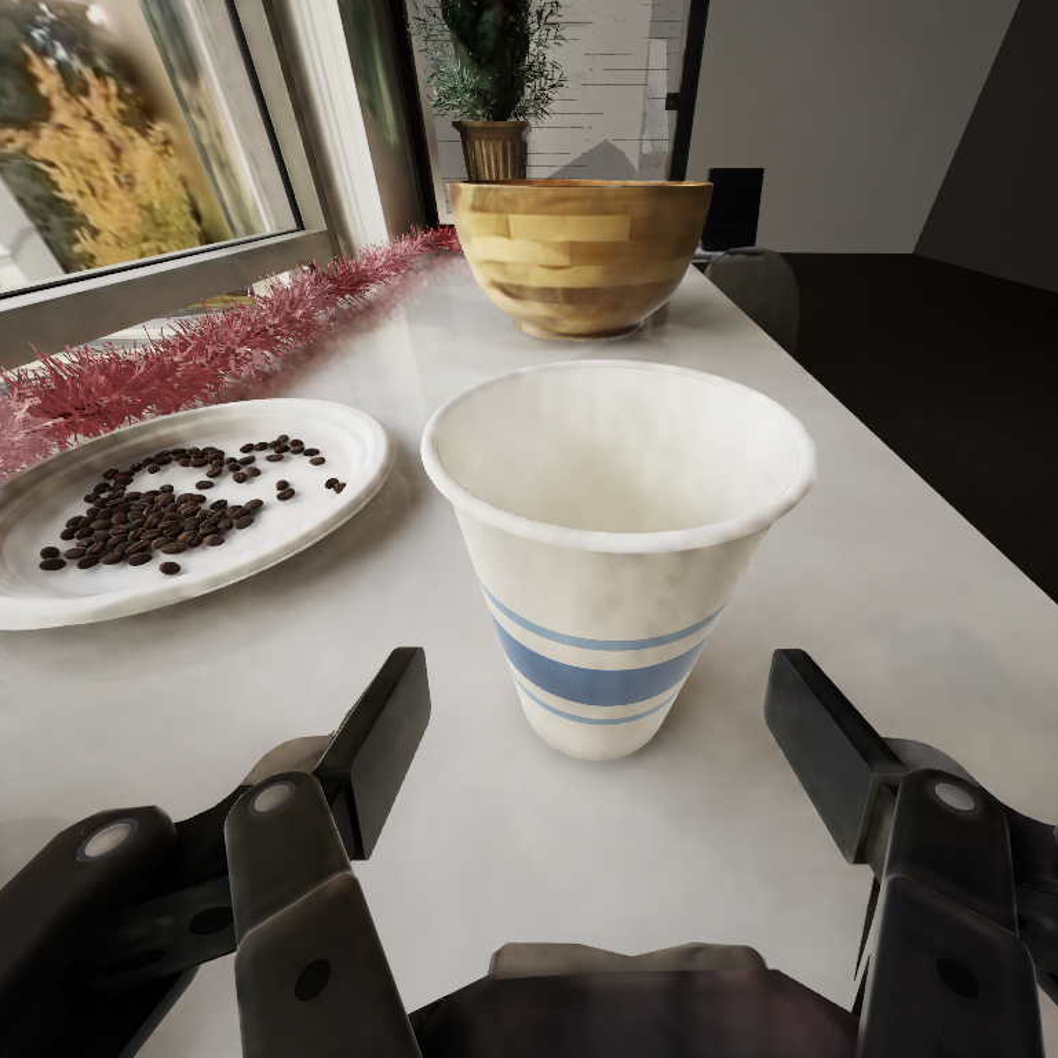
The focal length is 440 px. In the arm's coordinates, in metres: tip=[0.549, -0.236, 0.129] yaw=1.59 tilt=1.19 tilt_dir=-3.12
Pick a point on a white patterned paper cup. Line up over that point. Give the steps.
White patterned paper cup: pixel (634, 502)
Going straight down, the gripper lands at: (588, 726)
Offset right in the picture ~ 0.017 m
Offset up in the picture ~ 0.057 m
Picture right, in the arm's axes = (cos(yaw), sin(yaw)) = (cos(1.59), sin(1.59)) = (-0.019, 1.000)
Picture up, in the arm's axes = (-sin(yaw), cos(yaw)) = (-1.000, -0.019)
Move = offset right * picture right + offset up * picture up = 0.017 * (-0.019, 1.000) + 0.057 * (-1.000, -0.019) = (-0.057, 0.016) m
New position = tip + move = (0.549, -0.236) + (-0.057, 0.016) = (0.492, -0.220) m
Length of the move = sqrt((-0.057)**2 + 0.016**2) = 0.059 m
Already lined up (within 0.02 m)? 0.059 >= 0.02, so no
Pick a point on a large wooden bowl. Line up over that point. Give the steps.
Large wooden bowl: pixel (550, 248)
Going straight down, the gripper lands at: (588, 726)
Offset right in the picture ~ -0.026 m
Offset up in the picture ~ 0.423 m
Picture right, in the arm's axes = (cos(yaw), sin(yaw)) = (cos(1.59), sin(1.59)) = (-0.019, 1.000)
Picture up, in the arm's axes = (-sin(yaw), cos(yaw)) = (-1.000, -0.019)
Move = offset right * picture right + offset up * picture up = -0.026 * (-0.019, 1.000) + 0.423 * (-1.000, -0.019) = (-0.423, -0.034) m
New position = tip + move = (0.549, -0.236) + (-0.423, -0.034) = (0.126, -0.270) m
Length of the move = sqrt((-0.423)**2 + (-0.034)**2) = 0.424 m
Already lined up (within 0.02 m)? 0.424 >= 0.02, so no
